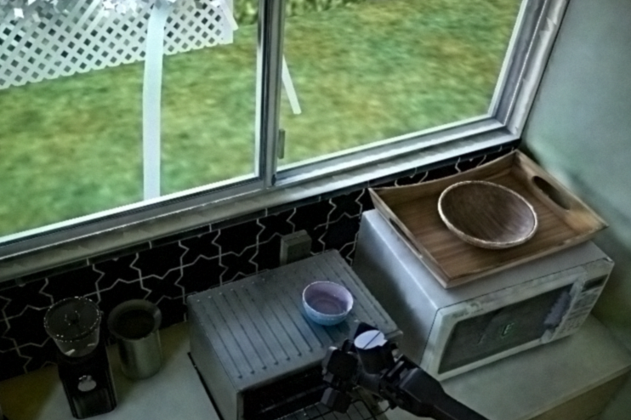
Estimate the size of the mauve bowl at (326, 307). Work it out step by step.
True span ≈ 11.4 cm
Opposite edges: (303, 300), (352, 300)
Apparent span = 352 - 303 = 49 px
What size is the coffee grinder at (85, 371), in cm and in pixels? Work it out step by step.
True span ≈ 30.0 cm
Opposite edges: (67, 298), (97, 415)
Apparent span = √((97 - 67)² + (415 - 298)²) = 121 px
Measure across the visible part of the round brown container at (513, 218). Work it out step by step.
True span ≈ 25.0 cm
Opposite edges: (438, 202), (537, 227)
Apparent span = √((537 - 438)² + (227 - 202)²) = 102 px
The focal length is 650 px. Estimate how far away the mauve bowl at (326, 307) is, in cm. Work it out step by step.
Depth = focal length · true span / apparent span = 650 · 11.4 / 49 = 151.2 cm
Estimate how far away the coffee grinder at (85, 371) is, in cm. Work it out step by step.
Depth = focal length · true span / apparent span = 650 · 30.0 / 121 = 161.2 cm
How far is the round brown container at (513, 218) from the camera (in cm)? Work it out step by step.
Depth = focal length · true span / apparent span = 650 · 25.0 / 102 = 159.3 cm
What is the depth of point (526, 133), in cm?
195.7
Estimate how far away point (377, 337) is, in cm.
120.5
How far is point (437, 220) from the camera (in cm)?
171.0
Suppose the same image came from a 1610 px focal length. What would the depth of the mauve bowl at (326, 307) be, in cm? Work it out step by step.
Depth = focal length · true span / apparent span = 1610 · 11.4 / 49 = 374.6 cm
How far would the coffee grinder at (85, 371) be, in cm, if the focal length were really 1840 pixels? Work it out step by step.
Depth = focal length · true span / apparent span = 1840 · 30.0 / 121 = 456.2 cm
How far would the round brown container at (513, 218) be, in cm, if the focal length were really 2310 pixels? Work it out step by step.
Depth = focal length · true span / apparent span = 2310 · 25.0 / 102 = 566.2 cm
